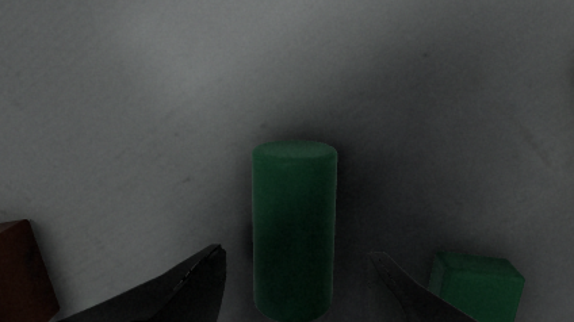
Estimate the left/right move needed to align the gripper with the spot at x=188, y=66.
It comes to 4.3 centimetres left.
Align with the spot at x=425, y=91: left or right?
Right!
State whether the spot at x=133, y=198 appears left or right of the gripper.
Left, no doubt.
How far does the TCP still need to travel forward to reach the level of the spot at x=188, y=66?
Still 5.3 centimetres.
